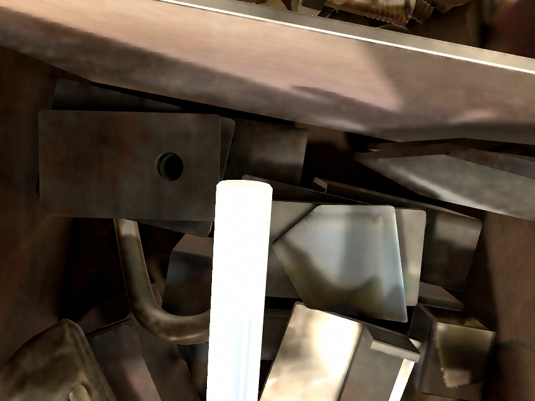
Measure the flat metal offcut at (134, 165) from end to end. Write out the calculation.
Real size ≈ 5.4 cm
Endpoints: (38, 163), (220, 167)
Size in the image = √((220 - 38)² + (167 - 163)²) = 182 px
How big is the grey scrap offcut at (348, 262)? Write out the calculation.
Real size ≈ 3.6 cm
Endpoints: (280, 261), (401, 263)
Size in the image = √((401 - 280)² + (263 - 261)²) = 121 px
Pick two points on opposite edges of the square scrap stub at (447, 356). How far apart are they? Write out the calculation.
Real size ≈ 2.9 cm
Endpoints: (441, 395), (456, 309)
Size in the image = √((456 - 441)² + (395 - 309)²) = 87 px
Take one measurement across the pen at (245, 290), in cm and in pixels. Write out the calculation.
Real size ≈ 1.0 cm
Endpoints: (211, 289), (265, 292)
Size in the image = √((265 - 211)² + (292 - 289)²) = 54 px
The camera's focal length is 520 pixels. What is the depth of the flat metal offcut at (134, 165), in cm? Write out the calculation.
Distance from the camera = focal length × real size / size in the image = 520 × 5.4 / 182 = 15.4 cm
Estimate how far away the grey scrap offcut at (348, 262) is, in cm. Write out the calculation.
Distance from the camera = focal length × real size / size in the image = 520 × 3.6 / 121 = 15.5 cm
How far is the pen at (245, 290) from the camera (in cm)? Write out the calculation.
Distance from the camera = focal length × real size / size in the image = 520 × 1.0 / 54 = 9.6 cm
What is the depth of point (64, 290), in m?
0.216
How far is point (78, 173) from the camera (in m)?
0.155
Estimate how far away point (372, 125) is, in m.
0.153
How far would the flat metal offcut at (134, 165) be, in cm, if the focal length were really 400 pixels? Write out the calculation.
Distance from the camera = focal length × real size / size in the image = 400 × 5.4 / 182 = 11.9 cm
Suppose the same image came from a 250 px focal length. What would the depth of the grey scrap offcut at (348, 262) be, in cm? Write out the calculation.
Distance from the camera = focal length × real size / size in the image = 250 × 3.6 / 121 = 7.4 cm
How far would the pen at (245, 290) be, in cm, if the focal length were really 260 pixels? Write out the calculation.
Distance from the camera = focal length × real size / size in the image = 260 × 1.0 / 54 = 4.8 cm
